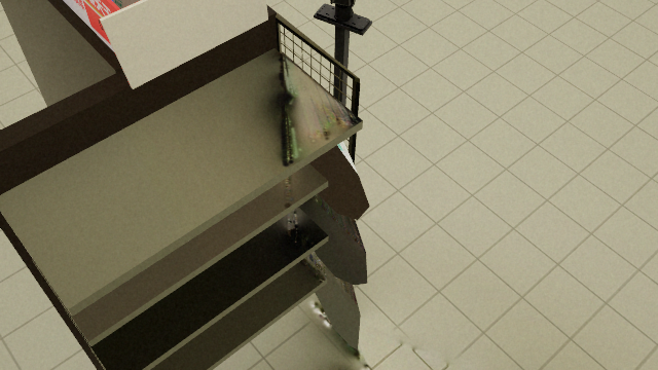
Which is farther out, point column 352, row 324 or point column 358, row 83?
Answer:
Point column 352, row 324.
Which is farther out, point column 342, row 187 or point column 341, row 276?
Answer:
Point column 341, row 276.
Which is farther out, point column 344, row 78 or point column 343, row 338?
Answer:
Point column 343, row 338.
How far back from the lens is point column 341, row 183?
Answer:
About 7.5 ft.
